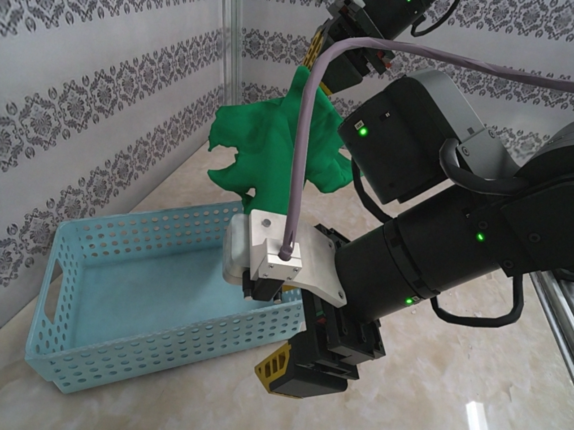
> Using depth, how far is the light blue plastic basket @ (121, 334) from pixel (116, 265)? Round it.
About 0.12 m, straight-line.
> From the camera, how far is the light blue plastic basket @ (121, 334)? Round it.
0.43 m or so.
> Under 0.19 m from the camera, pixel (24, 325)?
No.
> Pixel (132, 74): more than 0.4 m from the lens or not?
Yes.
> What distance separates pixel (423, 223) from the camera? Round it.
It's roughly 0.21 m from the lens.
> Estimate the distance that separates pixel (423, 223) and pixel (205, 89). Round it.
About 0.76 m, straight-line.
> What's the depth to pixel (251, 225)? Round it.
It's 0.22 m away.
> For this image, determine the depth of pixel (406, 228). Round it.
Somewhere near 0.21 m.
